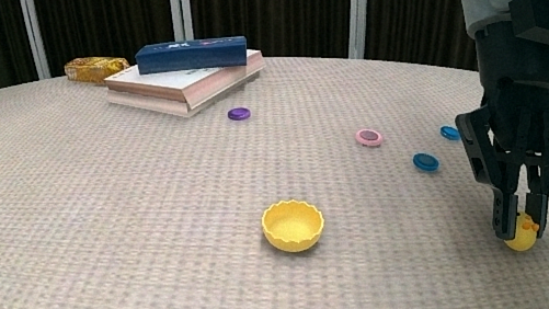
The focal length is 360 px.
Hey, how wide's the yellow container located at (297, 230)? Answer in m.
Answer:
0.047 m.
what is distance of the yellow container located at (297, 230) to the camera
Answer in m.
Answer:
0.278 m.
